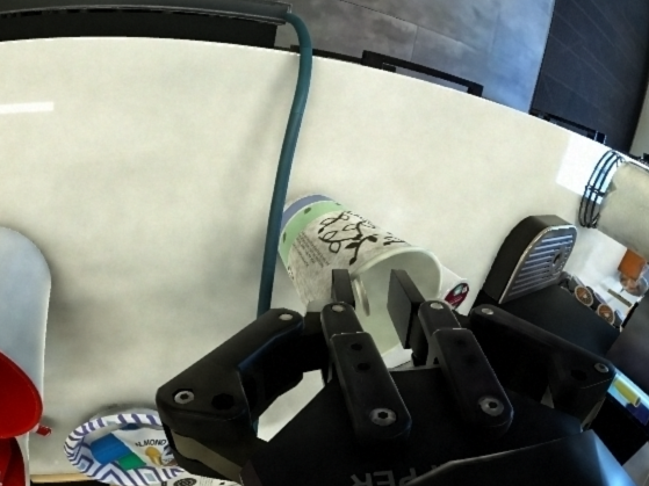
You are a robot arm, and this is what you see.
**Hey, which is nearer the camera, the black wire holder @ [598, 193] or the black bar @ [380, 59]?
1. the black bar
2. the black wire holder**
1

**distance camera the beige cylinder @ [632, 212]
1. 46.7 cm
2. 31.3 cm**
1

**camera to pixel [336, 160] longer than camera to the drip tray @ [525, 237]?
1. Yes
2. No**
2

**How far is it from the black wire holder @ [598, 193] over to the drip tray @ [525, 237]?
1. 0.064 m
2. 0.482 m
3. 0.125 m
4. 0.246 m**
4

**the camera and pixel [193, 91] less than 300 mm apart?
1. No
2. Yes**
2

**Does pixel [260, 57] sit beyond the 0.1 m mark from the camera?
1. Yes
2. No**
1

